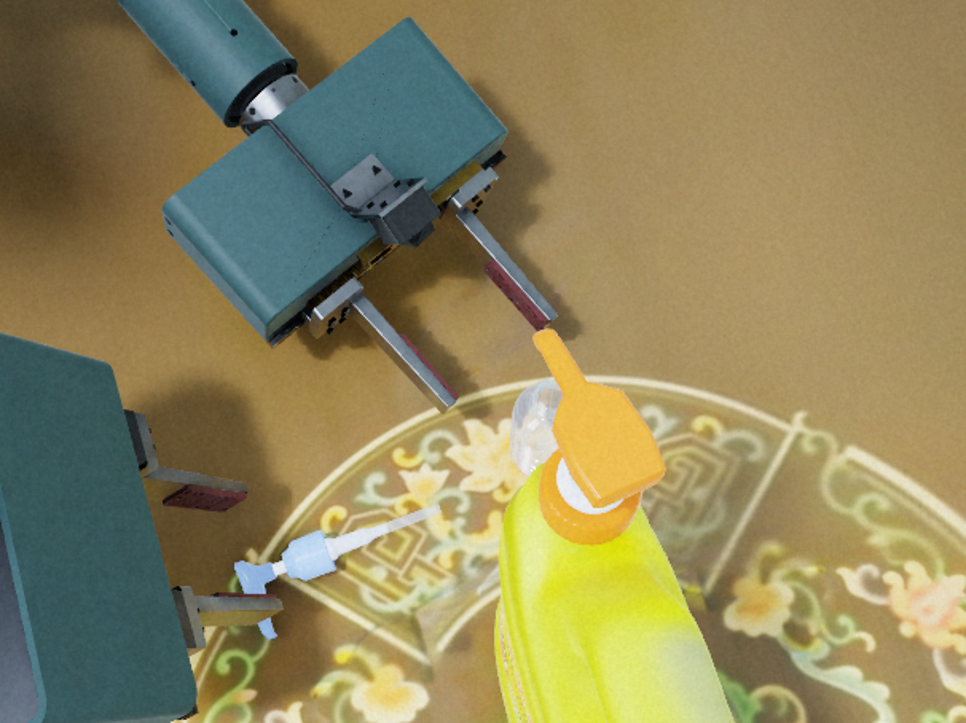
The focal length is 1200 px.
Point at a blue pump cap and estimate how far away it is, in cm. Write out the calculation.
Location: (318, 561)
Edge pixels: (240, 584), (438, 506)
Span in pixels = √((438 − 240)² + (584 − 506)²) = 213 px
Actual span ≈ 10.1 cm
Distance from the camera = focal length × actual span / span in pixels = 1200 × 10.1 / 213 = 56.9 cm
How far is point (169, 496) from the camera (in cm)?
52.3
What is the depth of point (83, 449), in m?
0.456
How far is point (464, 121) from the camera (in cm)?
56.7
